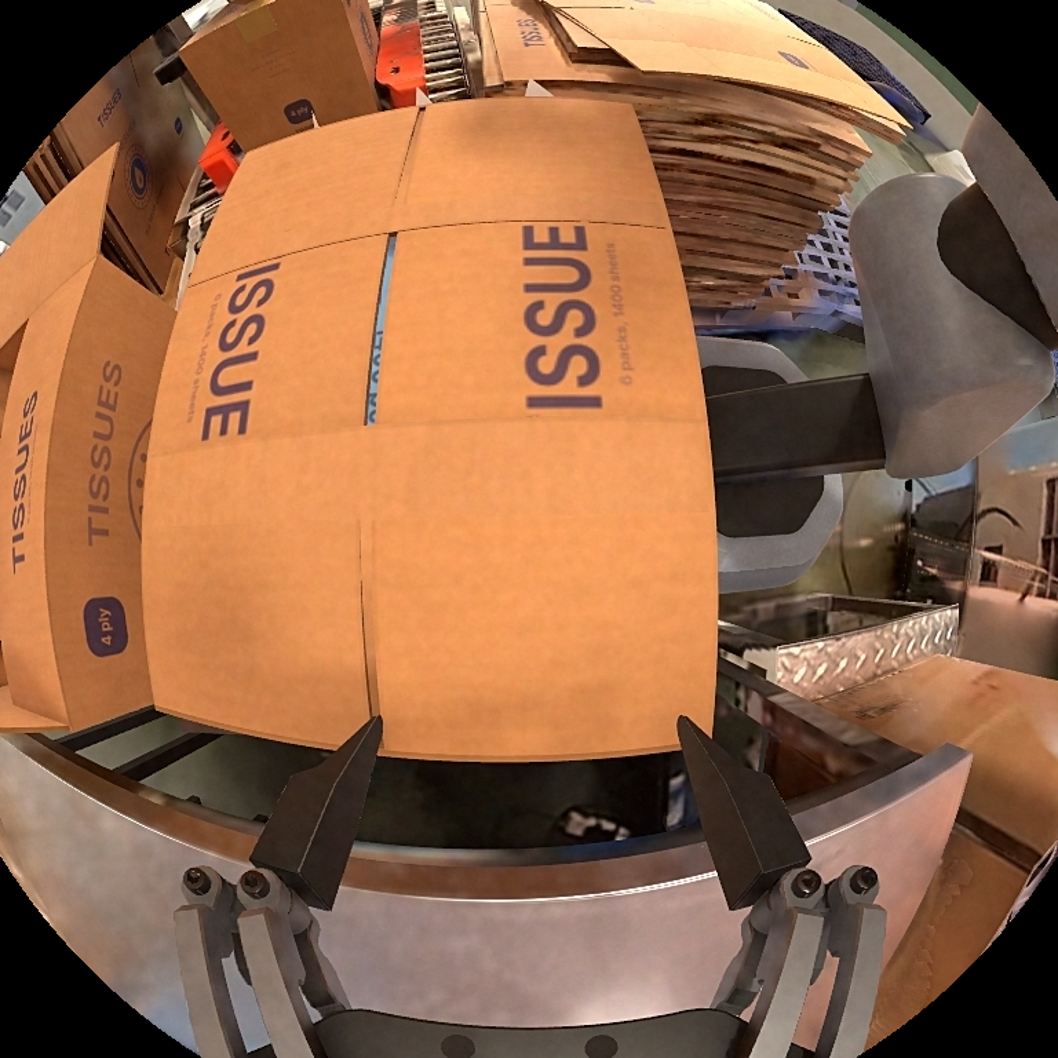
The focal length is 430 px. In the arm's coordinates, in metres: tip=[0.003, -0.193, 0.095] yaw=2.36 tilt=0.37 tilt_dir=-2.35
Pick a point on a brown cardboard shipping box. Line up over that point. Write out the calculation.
Brown cardboard shipping box: pixel (343, 575)
Where the gripper would land: (530, 687)
Offset right in the image: about -0.069 m
Offset up in the image: about 0.040 m
Image right, in the arm's axes = (cos(yaw), sin(yaw)) = (cos(2.36), sin(2.36)) = (-0.710, 0.704)
Image up, in the arm's axes = (-sin(yaw), cos(yaw)) = (-0.704, -0.710)
Move = offset right * image right + offset up * image up = -0.069 * (-0.710, 0.704) + 0.040 * (-0.704, -0.710) = (0.021, -0.077) m
Goal = tip + move = (0.003, -0.193) + (0.021, -0.077) = (0.024, -0.270) m
Length of the move = sqrt(0.021^2 + (-0.077)^2) = 0.080 m
Lined up before the move (within 0.02 m)? 0.080 >= 0.02, so no
